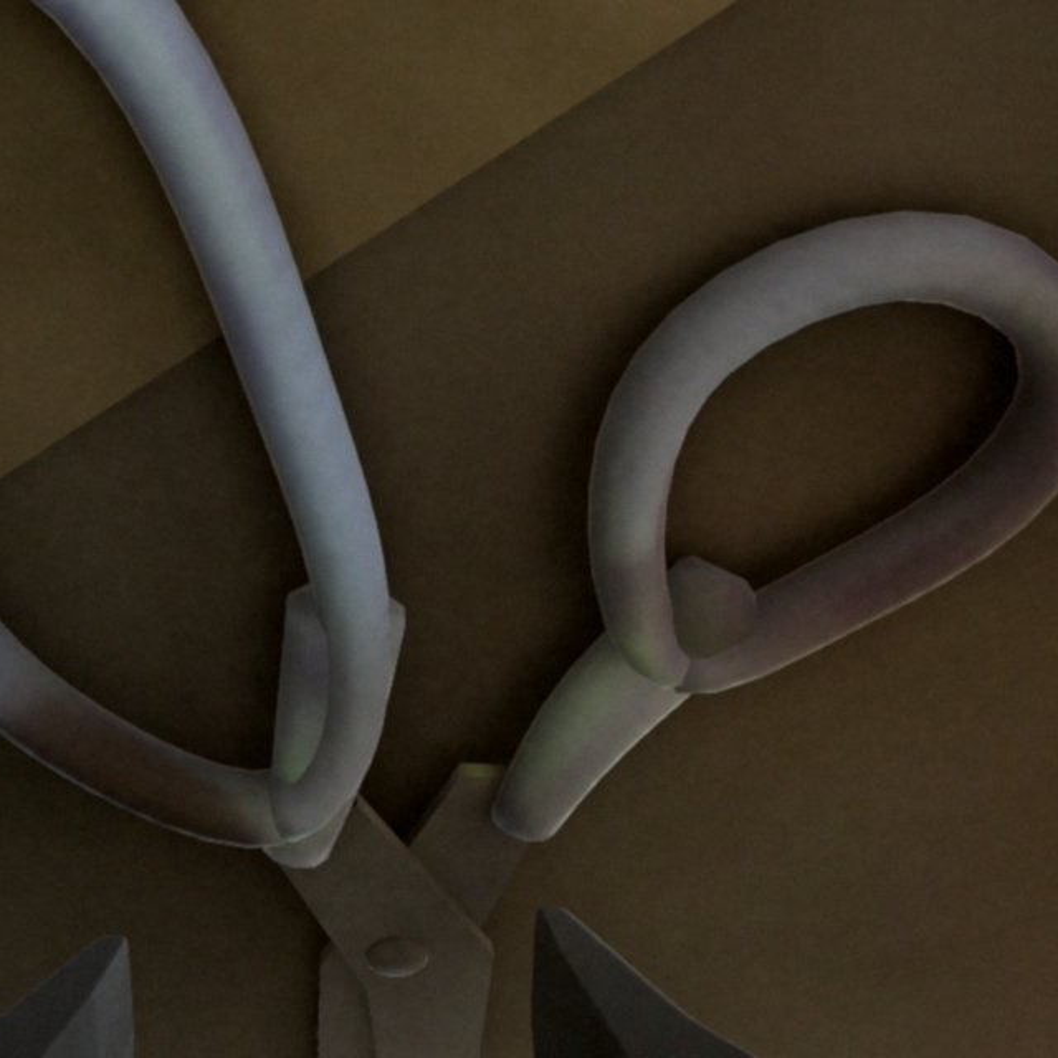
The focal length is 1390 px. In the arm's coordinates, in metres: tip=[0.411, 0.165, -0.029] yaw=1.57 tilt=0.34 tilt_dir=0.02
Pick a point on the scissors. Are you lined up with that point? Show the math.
Scissors: pixel (404, 953)
Where the gripper would land: (333, 912)
Offset right in the picture ~ 0.008 m
Offset up in the picture ~ -0.007 m
Picture right, in the arm's axes = (cos(yaw), sin(yaw)) = (cos(1.57), sin(1.57)) = (0.001, 1.000)
Picture up, in the arm's axes = (-sin(yaw), cos(yaw)) = (-1.000, 0.001)
Move = offset right * picture right + offset up * picture up = 0.008 * (0.001, 1.000) + (-0.007) * (-1.000, 0.001) = (0.007, 0.008) m
Goal = tip + move = (0.411, 0.165) + (0.007, 0.008) = (0.418, 0.173) m
Distance to move = sqrt(0.007**2 + 0.008**2) = 0.011 m
Lined up (within 0.02 m)? 0.011 < 0.02, so yes
